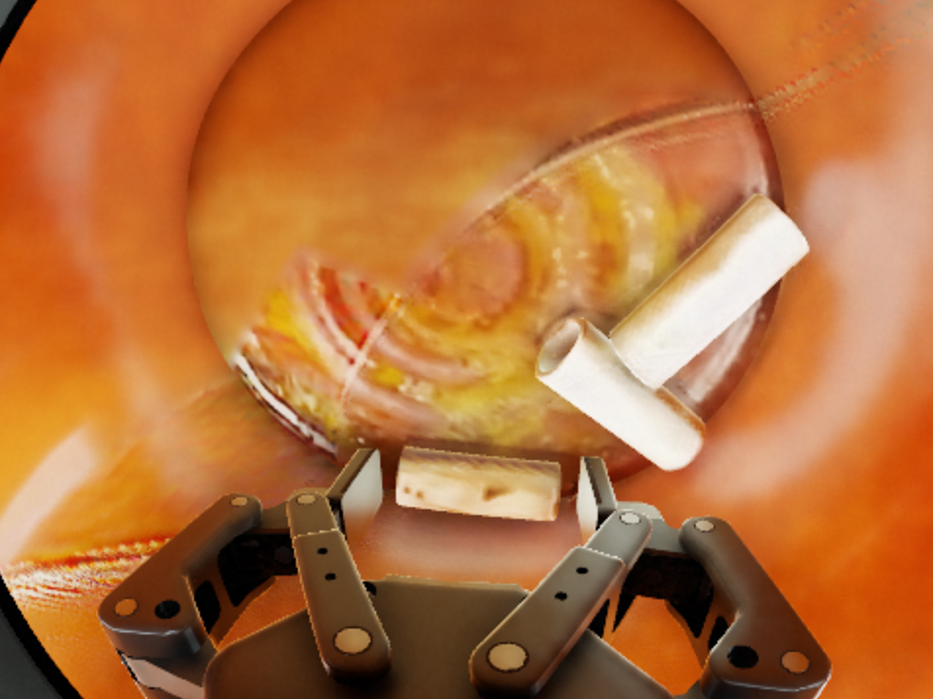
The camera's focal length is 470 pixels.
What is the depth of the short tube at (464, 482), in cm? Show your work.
True span ~ 5.7 cm
Endpoints: (397, 475), (560, 493)
Apparent span = sqrt((560 - 397)**2 + (493 - 475)**2) = 164 px
Depth = focal length * true span / apparent span = 470 * 5.7 / 164 = 16.3 cm
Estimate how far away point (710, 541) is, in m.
0.098
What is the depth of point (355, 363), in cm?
15.2
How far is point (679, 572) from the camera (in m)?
0.102
